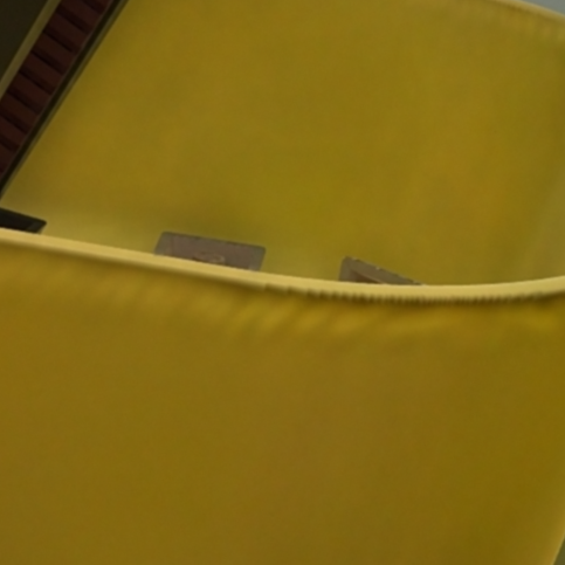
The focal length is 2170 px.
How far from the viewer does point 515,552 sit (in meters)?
0.24

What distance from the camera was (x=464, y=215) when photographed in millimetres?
359

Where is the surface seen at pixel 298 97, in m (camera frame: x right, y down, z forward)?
(0.003, -0.031, 0.365)

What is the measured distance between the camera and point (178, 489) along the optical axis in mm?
226

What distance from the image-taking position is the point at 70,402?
0.733 feet

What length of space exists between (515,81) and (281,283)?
0.476 feet

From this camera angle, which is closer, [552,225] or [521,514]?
[521,514]

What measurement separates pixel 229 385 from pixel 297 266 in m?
0.15

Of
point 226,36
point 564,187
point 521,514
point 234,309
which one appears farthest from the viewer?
point 226,36

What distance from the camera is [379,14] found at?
361 millimetres

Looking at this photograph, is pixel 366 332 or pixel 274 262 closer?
pixel 366 332

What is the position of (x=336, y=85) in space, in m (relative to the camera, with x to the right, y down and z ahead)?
(0.009, -0.033, 0.364)

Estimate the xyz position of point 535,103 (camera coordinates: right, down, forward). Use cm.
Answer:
(4.0, -2.9, 34.8)

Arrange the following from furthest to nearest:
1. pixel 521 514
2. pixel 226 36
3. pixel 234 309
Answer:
pixel 226 36, pixel 521 514, pixel 234 309

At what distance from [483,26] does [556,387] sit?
133mm

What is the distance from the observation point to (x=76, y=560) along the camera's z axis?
232 mm

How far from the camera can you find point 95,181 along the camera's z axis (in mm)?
372

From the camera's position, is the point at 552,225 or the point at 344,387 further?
the point at 552,225

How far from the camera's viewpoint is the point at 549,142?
0.34 metres

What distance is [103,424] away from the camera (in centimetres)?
22.4

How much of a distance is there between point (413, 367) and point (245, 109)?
0.15 metres

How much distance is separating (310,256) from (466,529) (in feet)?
0.46

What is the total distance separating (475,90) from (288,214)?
0.04 meters
